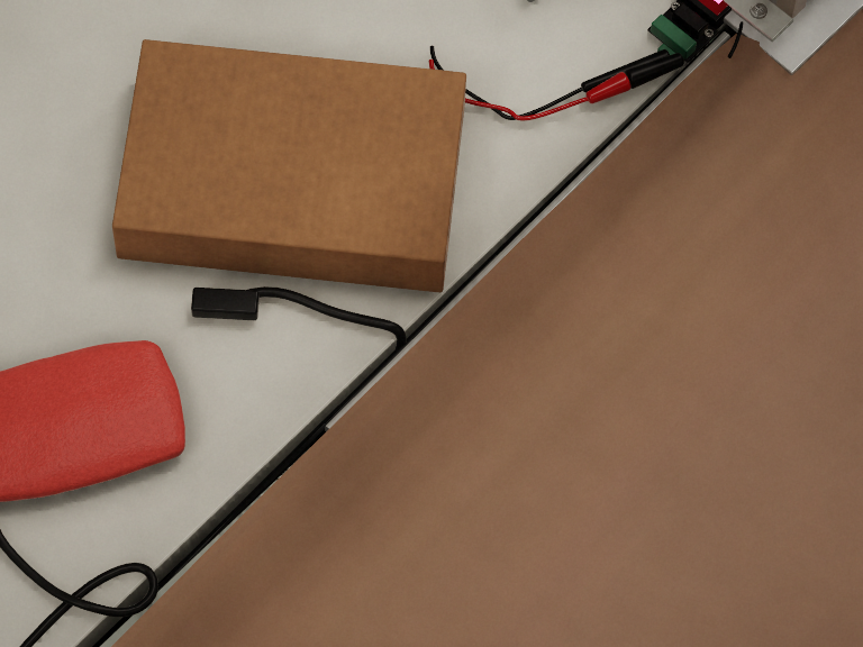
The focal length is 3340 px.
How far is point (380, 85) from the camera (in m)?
2.038
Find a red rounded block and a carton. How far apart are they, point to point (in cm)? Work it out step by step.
Red rounded block: at (127, 393), depth ~ 197.1 cm
Carton: at (247, 149), depth ~ 201.8 cm
Offset in the image plane ~ 16.1 cm
Depth offset = 201.8 - 197.1 = 4.7 cm
Total distance = sqrt(offset in the image plane**2 + depth offset**2) = sqrt(16.1**2 + 4.7**2) = 16.8 cm
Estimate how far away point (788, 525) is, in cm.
196.8
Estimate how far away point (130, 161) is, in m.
2.013
